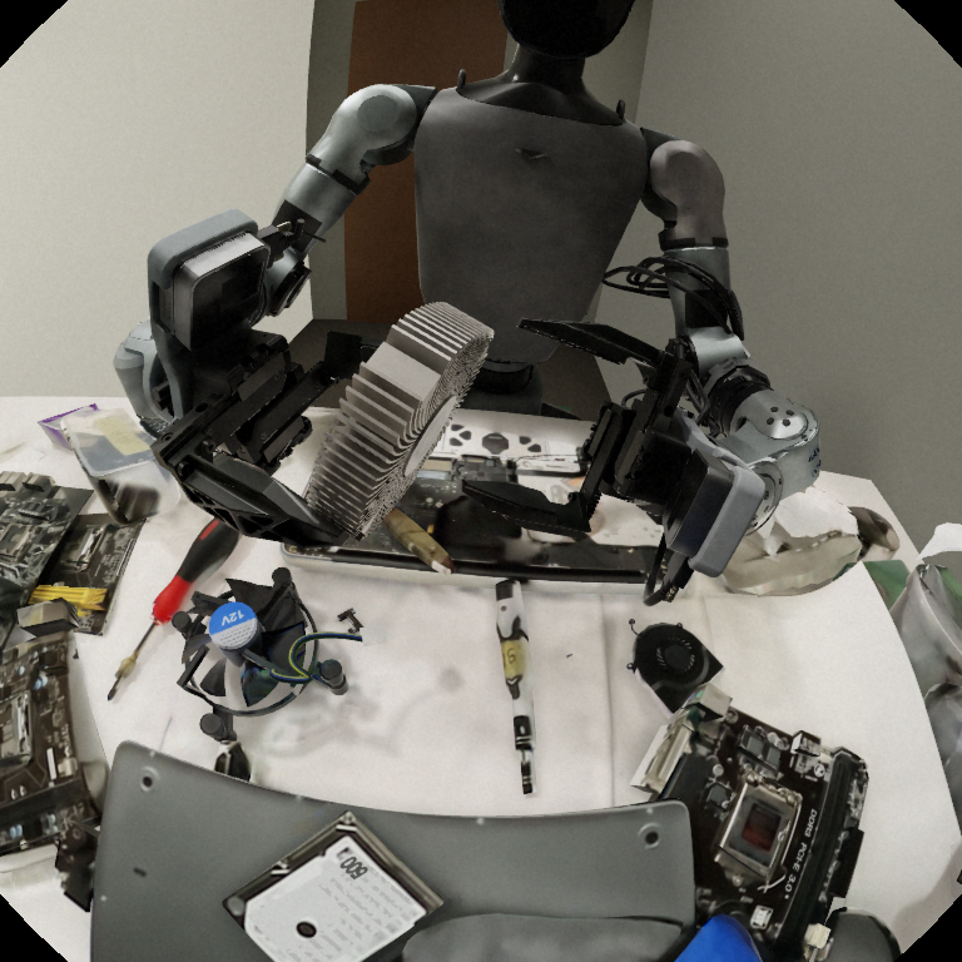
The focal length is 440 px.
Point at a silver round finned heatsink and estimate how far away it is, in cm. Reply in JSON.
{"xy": [408, 386], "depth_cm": 11.2}
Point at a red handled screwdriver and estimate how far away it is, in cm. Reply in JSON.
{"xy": [214, 556], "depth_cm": 30.1}
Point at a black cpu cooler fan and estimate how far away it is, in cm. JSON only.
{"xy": [237, 629], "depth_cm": 22.2}
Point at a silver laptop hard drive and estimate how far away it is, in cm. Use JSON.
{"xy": [331, 896], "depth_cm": 13.2}
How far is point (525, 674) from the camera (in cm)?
26.7
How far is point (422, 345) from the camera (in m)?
0.112
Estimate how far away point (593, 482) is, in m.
0.250
